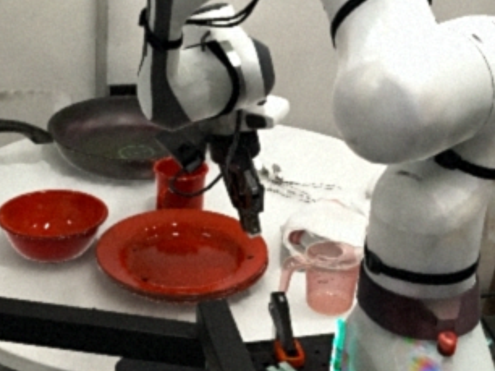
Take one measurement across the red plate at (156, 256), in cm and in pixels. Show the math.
Real size ≈ 25.7 cm
Opposite edges: (95, 253), (268, 253)
Size in pixels = 268 - 95 = 173 px
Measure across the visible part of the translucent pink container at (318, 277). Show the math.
Real size ≈ 10.4 cm
Opposite edges: (312, 310), (327, 240)
Size in pixels = √((327 - 312)² + (310 - 240)²) = 72 px
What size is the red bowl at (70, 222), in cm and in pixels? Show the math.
Real size ≈ 14.5 cm
Opposite edges: (0, 226), (99, 226)
Size in pixels = 99 - 0 = 99 px
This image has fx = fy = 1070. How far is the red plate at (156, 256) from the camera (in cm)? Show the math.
Distance = focal length · real size / size in pixels = 1070 · 25.7 / 173 = 159.0 cm
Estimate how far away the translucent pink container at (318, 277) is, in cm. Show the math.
Distance = focal length · real size / size in pixels = 1070 · 10.4 / 72 = 154.6 cm
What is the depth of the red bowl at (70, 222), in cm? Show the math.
Distance = focal length · real size / size in pixels = 1070 · 14.5 / 99 = 156.7 cm
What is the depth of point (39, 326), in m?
0.771
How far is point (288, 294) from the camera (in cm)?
158.8
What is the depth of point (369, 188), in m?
1.906
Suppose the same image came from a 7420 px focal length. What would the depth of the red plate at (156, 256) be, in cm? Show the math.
Distance = focal length · real size / size in pixels = 7420 · 25.7 / 173 = 1102.3 cm
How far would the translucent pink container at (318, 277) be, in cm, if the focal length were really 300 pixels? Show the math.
Distance = focal length · real size / size in pixels = 300 · 10.4 / 72 = 43.3 cm
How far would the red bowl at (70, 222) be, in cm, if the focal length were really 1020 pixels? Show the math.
Distance = focal length · real size / size in pixels = 1020 · 14.5 / 99 = 149.4 cm
